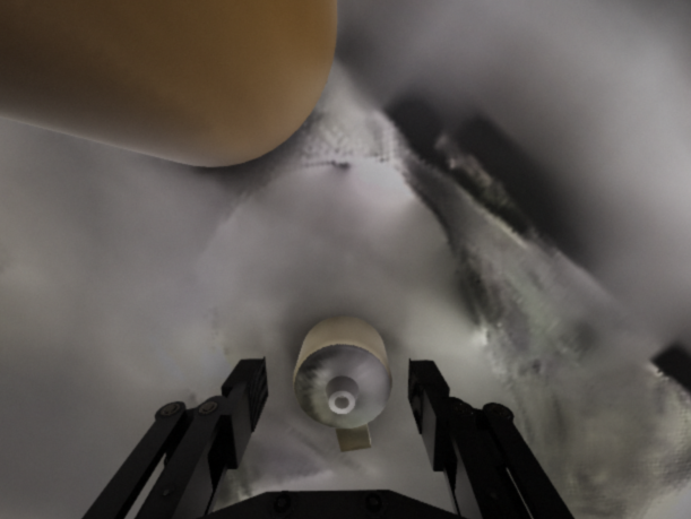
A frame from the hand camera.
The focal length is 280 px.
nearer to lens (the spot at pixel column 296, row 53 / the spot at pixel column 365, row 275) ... spot at pixel column 296, row 53
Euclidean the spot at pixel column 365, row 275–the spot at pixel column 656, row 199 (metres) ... 0.117
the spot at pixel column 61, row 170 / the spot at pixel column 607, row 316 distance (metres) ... 0.230
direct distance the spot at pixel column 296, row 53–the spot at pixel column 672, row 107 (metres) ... 0.137
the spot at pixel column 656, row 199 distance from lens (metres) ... 0.109
